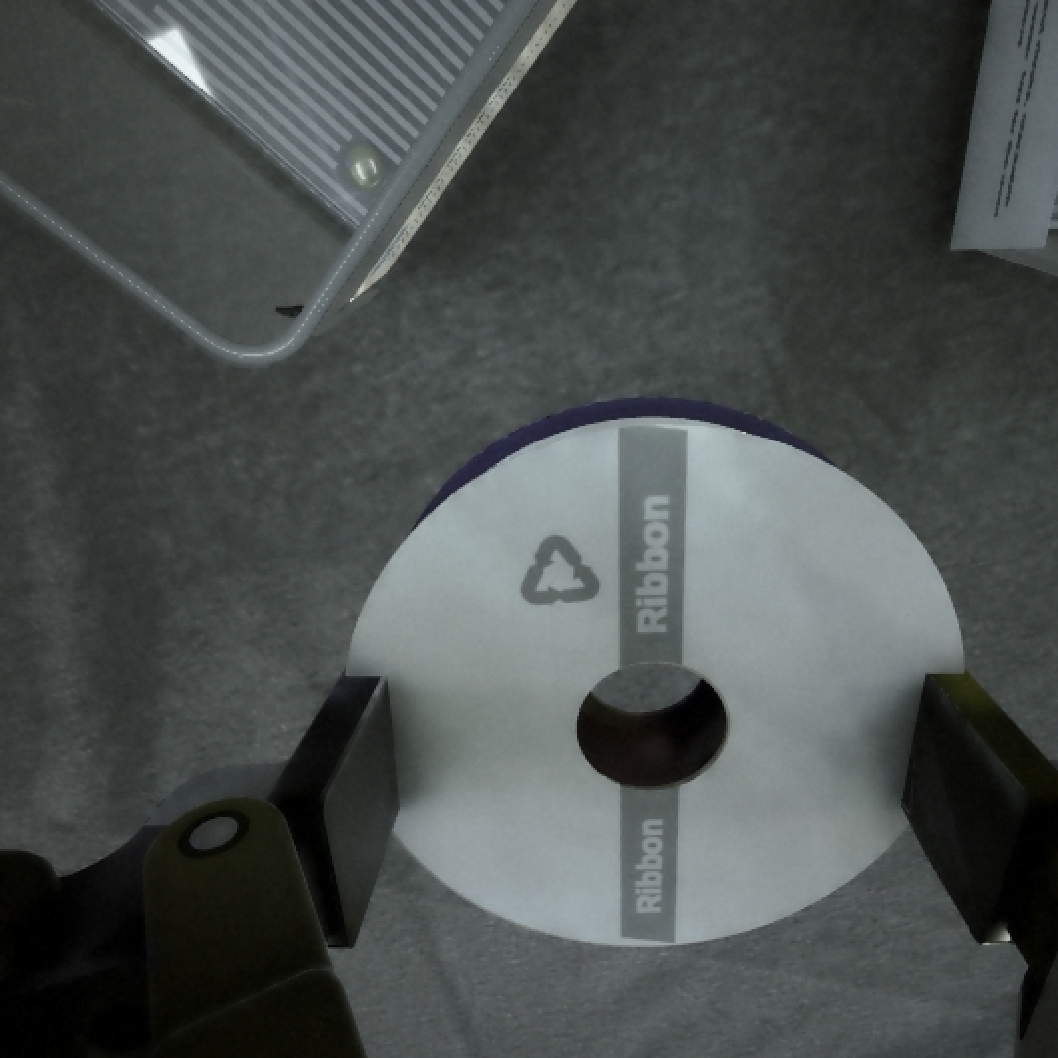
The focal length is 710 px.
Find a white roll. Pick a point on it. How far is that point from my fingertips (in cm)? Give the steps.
Where the fingertips would meet: at (640, 665), depth ≈ 11.7 cm
White roll: at (482, 671), depth ≈ 9.3 cm
Forward = object depth - fingertip depth = 9.3 - 11.7 = -2.4 cm
Right of the fingertips ≈ -2.3 cm
Down from the fingertips ≈ -0.3 cm
Total distance = √(forward² + right² + down²) = √((-2.4)² + (-2.3)² + (-0.3)²) = 3.3 cm
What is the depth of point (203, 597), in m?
0.195
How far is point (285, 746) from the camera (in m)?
0.216
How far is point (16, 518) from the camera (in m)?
0.186
